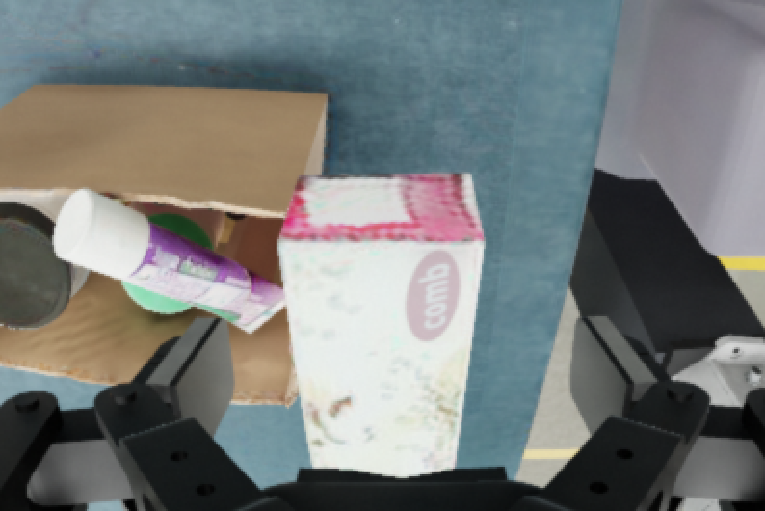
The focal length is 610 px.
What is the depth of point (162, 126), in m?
0.326
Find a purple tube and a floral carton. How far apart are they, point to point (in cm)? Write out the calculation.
Purple tube: at (251, 305), depth ≈ 34.2 cm
Floral carton: at (361, 330), depth ≈ 19.0 cm
Gap across the image ≈ 8.1 cm
Depth gap = 34.2 - 19.0 = 15.2 cm
Total distance = sqrt(gap across the image^2 + depth gap^2) = sqrt(8.1^2 + 15.2^2) = 17.2 cm
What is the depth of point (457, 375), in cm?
20.3
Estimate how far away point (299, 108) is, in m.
0.370
